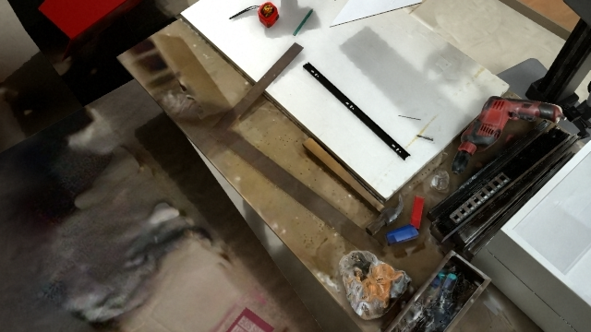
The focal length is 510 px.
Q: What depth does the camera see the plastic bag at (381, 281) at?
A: 4.1 ft
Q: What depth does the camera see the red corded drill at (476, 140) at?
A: 4.6 ft
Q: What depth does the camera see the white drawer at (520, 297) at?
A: 4.0 ft
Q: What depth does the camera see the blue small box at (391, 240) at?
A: 4.4 ft
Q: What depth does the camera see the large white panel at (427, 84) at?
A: 5.1 ft
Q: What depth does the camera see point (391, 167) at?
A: 4.7 ft
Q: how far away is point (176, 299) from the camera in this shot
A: 4.9 ft
